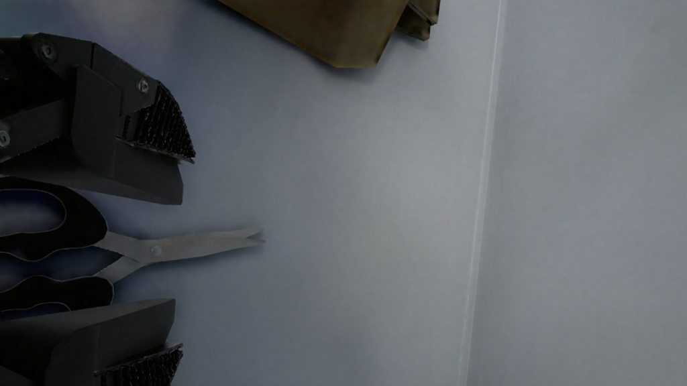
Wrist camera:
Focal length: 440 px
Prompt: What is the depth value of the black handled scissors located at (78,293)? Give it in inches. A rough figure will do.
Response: 7

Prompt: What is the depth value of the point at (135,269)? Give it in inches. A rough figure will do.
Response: 8

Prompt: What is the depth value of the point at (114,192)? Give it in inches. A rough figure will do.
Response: 6

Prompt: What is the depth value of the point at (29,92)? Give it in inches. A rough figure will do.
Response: 4

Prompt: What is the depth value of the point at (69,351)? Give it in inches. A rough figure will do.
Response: 4

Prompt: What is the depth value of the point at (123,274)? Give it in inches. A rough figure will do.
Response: 8

